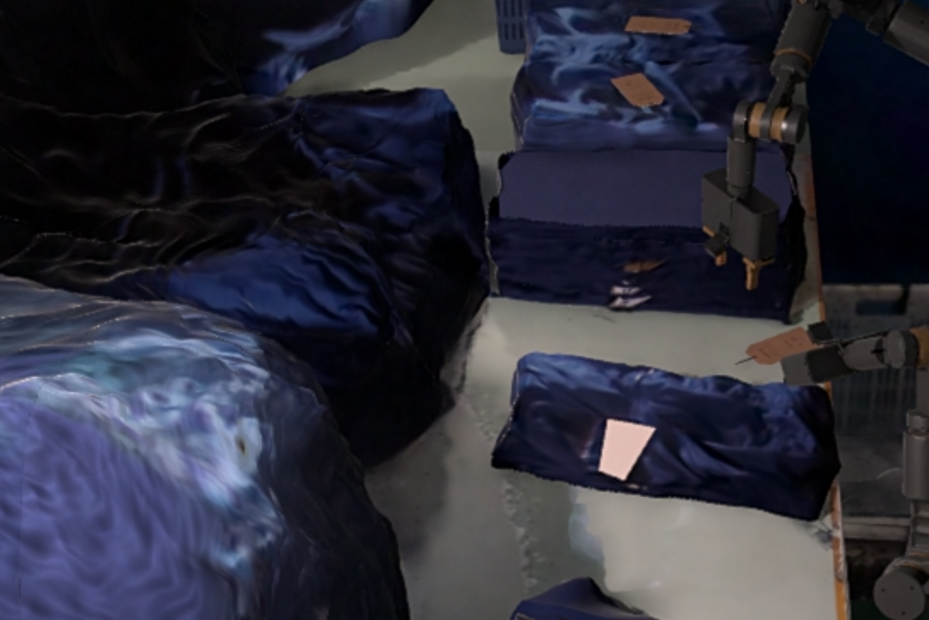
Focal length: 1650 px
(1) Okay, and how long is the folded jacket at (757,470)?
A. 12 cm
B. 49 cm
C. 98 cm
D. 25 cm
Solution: B. 49 cm
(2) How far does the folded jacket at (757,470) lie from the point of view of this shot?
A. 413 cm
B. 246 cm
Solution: B. 246 cm
